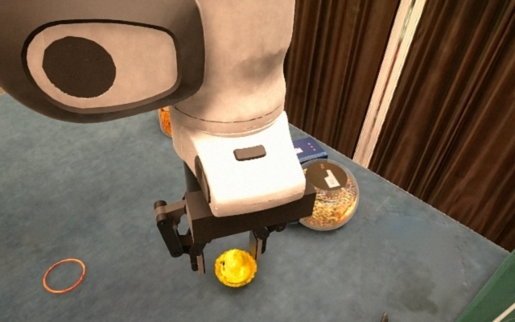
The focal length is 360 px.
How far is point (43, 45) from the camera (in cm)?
16.7
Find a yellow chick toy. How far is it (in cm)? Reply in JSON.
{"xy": [229, 266], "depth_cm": 41.1}
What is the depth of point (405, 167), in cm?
85.3
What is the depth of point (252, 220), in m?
0.256
